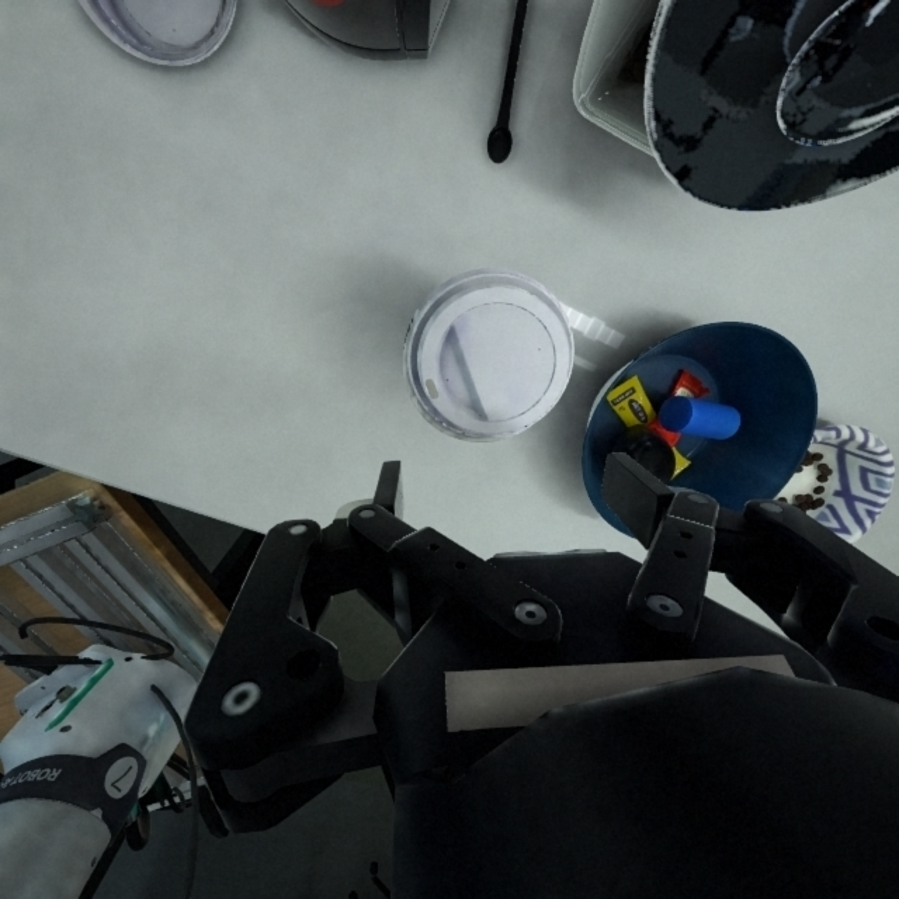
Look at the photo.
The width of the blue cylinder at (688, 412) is 28 mm.
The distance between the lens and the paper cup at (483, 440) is 223 mm.
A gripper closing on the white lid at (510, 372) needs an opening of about 89 mm.
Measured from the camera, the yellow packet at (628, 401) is 326 mm away.
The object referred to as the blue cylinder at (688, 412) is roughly 66 mm long.
